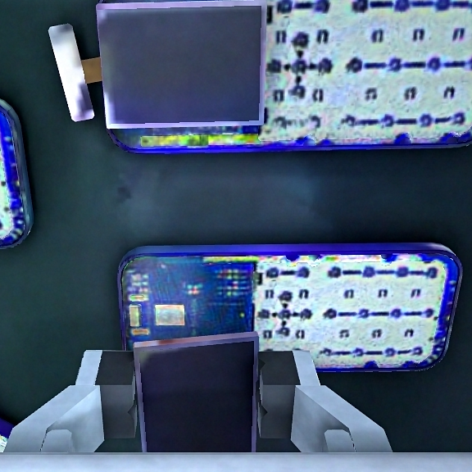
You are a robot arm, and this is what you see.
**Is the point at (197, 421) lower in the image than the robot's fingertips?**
Yes.

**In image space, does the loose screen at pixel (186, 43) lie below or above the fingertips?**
Above.

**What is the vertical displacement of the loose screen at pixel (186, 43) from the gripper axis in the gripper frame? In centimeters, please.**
8 centimetres up.

